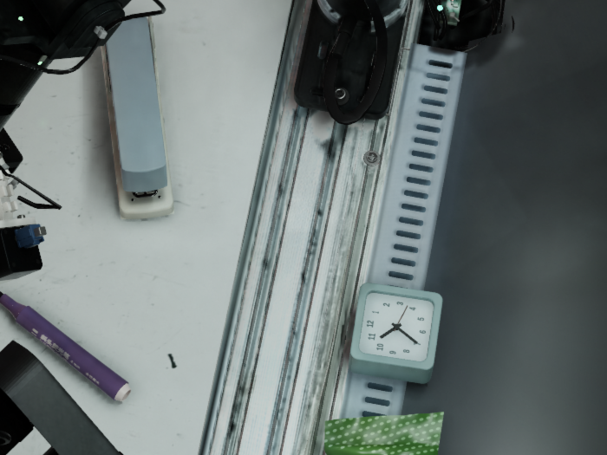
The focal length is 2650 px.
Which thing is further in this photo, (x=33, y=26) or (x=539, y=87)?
(x=539, y=87)

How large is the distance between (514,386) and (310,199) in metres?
0.206

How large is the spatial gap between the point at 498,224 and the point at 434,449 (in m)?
0.195

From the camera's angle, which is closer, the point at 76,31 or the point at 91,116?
the point at 76,31

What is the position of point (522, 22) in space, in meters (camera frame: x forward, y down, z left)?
(2.017, -0.156, -0.167)

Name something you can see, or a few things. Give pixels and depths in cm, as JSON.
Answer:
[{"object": "stapler", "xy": [141, 157], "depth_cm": 188.6}, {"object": "pale green clock", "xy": [394, 341], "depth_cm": 187.7}, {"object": "purple pen", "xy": [105, 381], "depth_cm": 187.1}]

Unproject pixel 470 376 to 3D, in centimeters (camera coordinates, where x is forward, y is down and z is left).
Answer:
(190.2, 10.7, -12.0)

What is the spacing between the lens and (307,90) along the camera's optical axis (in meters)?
1.958

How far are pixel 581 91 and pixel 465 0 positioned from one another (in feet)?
0.436

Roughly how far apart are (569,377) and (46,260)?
15.23 inches

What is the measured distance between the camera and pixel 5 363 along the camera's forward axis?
142.3 cm

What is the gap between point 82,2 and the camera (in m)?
1.664

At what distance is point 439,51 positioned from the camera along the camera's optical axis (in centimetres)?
199.8

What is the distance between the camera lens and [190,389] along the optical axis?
188.7cm

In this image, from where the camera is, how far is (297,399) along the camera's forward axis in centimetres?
189.0

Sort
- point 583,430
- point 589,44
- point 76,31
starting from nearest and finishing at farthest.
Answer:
point 76,31 < point 583,430 < point 589,44

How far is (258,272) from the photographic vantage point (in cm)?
192.8

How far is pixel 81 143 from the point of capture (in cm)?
196.0
